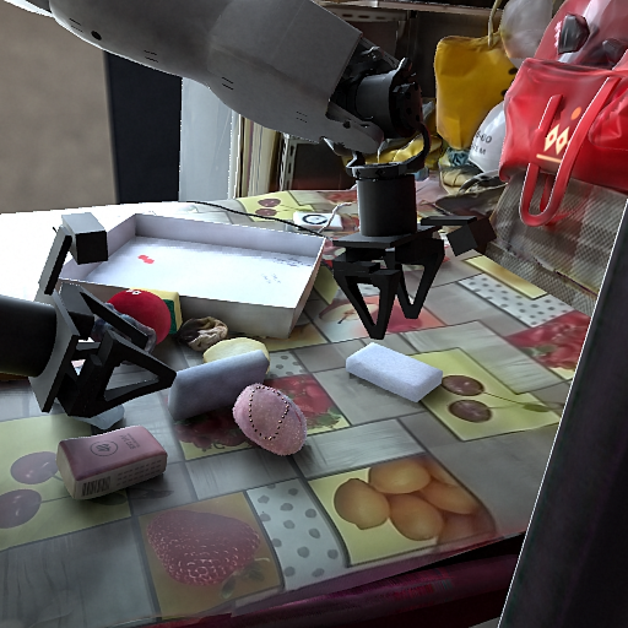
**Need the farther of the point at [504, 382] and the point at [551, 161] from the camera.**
My answer is the point at [551, 161].

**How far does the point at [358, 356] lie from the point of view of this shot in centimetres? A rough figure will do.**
That's 69cm.

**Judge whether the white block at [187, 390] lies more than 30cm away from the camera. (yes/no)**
Yes.

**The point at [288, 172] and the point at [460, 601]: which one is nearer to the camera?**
Closer: the point at [460, 601]

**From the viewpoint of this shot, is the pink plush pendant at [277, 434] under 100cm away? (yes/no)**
Yes.

